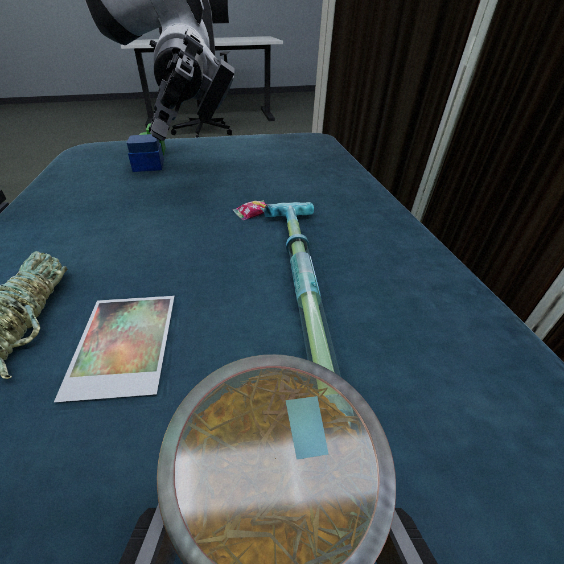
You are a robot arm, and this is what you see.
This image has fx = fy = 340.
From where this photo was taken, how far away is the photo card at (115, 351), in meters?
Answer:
0.328 m
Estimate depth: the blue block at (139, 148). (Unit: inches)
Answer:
27.8 in
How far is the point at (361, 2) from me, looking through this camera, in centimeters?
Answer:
107.8 cm
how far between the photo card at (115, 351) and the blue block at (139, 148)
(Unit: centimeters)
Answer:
52.6 cm
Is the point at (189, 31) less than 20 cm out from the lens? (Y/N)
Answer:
N
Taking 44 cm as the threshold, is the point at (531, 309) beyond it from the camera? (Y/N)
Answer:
Y
